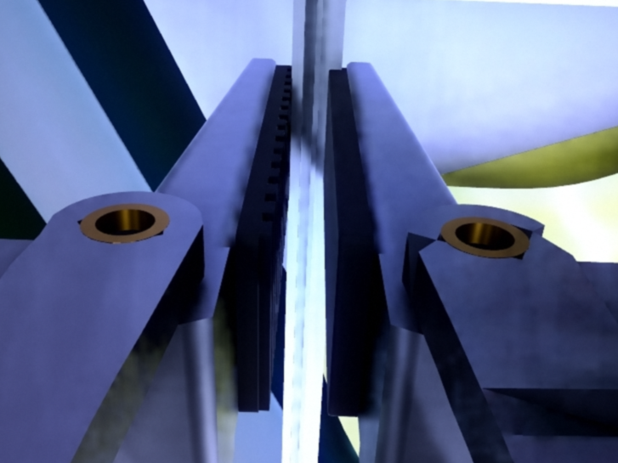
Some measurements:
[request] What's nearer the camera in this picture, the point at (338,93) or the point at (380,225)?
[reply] the point at (380,225)
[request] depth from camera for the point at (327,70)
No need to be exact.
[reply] about 11 cm
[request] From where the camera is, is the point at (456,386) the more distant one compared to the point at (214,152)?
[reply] nope
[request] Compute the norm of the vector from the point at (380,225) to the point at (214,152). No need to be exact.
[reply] about 2 cm
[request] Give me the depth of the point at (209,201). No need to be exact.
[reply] about 6 cm
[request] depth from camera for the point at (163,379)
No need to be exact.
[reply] about 4 cm
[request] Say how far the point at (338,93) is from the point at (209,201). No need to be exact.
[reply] about 4 cm
